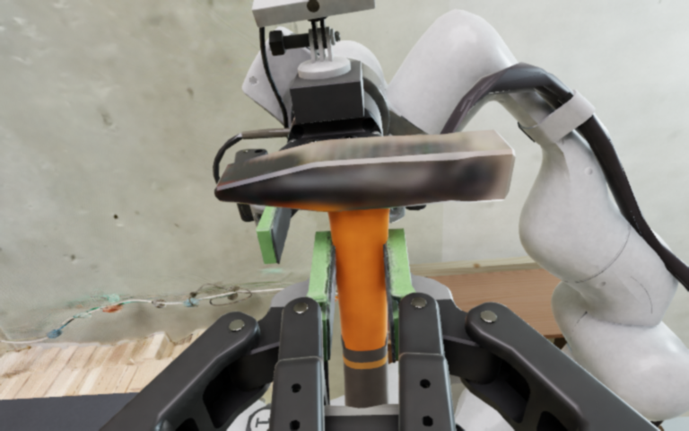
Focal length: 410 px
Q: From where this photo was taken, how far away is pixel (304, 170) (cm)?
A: 12.9
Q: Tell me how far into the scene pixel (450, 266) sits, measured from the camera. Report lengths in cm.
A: 108.8
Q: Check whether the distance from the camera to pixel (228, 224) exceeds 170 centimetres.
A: No.
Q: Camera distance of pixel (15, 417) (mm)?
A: 708
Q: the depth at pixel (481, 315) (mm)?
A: 113
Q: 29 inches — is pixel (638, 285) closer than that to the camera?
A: Yes.
